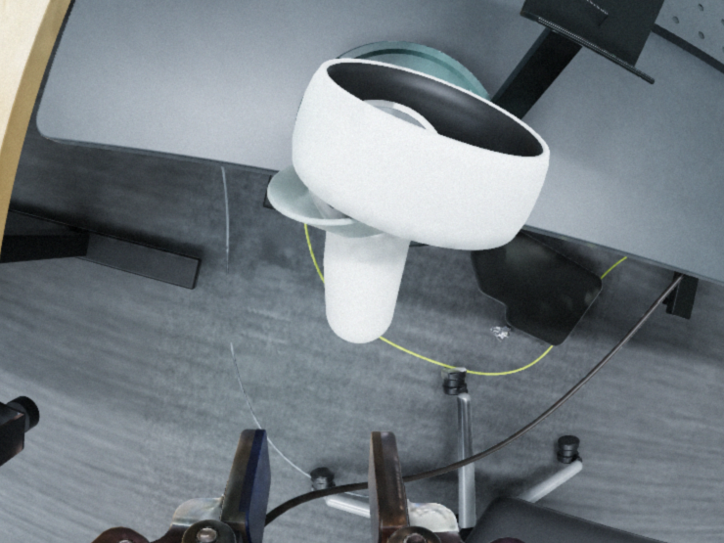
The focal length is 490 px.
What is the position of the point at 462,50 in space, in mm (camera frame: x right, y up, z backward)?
(59, 129, -260)

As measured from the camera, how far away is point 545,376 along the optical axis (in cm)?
106.0

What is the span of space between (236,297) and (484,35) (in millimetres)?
828

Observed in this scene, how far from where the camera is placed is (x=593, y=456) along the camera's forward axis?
1088 millimetres

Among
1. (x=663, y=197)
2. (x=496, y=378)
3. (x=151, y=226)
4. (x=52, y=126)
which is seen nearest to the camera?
(x=52, y=126)

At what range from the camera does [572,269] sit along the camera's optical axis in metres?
0.985

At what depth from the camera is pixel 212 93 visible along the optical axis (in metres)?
0.250

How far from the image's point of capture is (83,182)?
94.8 centimetres

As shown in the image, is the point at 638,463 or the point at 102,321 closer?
the point at 102,321

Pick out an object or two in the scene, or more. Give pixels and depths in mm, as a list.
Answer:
- hand controller (370, 122): 121 mm

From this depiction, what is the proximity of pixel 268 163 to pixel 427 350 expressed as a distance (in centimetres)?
83.2

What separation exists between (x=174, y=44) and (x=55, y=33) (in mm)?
114

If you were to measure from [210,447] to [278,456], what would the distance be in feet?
0.506

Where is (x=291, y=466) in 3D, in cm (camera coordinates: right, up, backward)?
(-15.7, -43.6, -102.5)

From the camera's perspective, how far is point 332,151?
128mm

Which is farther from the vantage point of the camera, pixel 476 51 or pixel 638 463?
pixel 638 463

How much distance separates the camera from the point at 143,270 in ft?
3.072

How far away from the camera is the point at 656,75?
27.3cm
